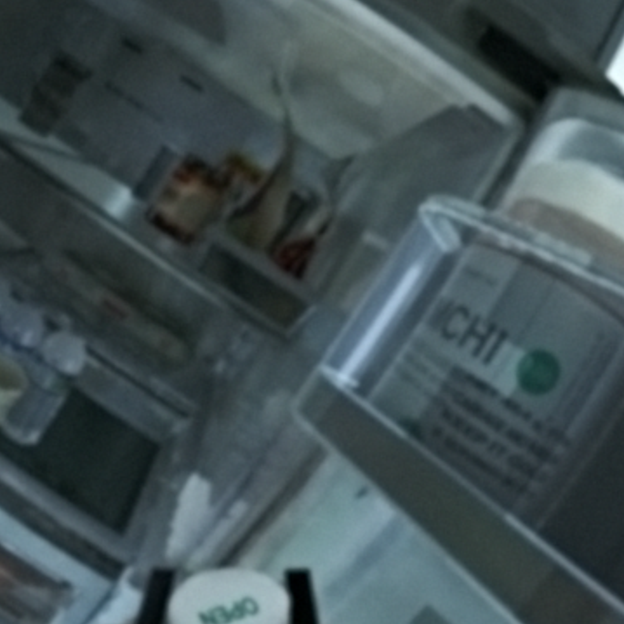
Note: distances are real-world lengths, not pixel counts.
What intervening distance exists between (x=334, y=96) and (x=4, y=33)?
58.7cm

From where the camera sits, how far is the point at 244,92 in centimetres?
92.0

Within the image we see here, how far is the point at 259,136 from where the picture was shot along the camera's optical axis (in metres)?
0.98

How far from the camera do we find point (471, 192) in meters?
0.38

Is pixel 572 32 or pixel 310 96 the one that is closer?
pixel 572 32

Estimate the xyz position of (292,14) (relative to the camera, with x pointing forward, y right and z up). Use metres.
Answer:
(0.447, -0.013, 0.264)

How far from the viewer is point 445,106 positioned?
0.45 metres

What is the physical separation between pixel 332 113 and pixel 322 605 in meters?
0.58

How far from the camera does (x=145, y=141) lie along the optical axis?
3.041 ft

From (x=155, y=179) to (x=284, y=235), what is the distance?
218 millimetres

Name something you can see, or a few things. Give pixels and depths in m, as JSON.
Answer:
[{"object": "door bin", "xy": [590, 504], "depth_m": 0.126}]

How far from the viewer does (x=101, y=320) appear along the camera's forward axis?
2.657ft

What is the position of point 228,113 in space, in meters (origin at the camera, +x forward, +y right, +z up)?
(0.949, -0.149, 0.355)

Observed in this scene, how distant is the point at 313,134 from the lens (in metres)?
0.91

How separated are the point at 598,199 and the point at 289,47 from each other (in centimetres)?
46.9

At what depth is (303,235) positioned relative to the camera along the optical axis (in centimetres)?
64.2

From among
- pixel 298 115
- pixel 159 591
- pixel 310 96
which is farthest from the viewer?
pixel 298 115

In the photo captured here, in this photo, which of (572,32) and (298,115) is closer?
(572,32)
